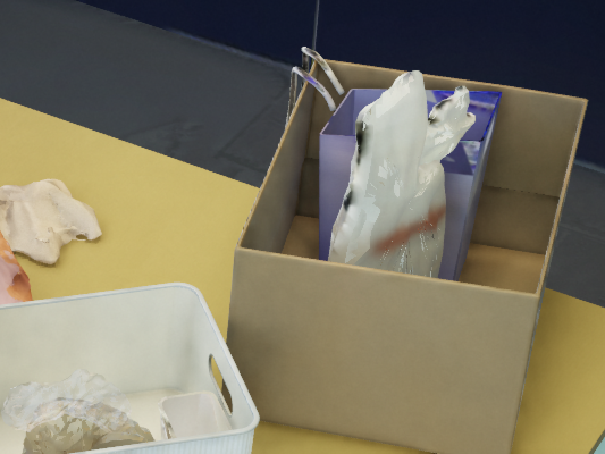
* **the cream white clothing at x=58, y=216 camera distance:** 12.7 feet
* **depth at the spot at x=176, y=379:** 11.8 feet
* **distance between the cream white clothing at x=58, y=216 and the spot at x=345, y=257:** 1.8 feet
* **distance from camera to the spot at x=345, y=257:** 11.4 feet
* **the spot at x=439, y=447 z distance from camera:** 11.6 feet
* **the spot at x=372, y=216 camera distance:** 11.4 feet
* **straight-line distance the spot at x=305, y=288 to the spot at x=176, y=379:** 0.8 feet
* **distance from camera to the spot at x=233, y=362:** 11.2 feet
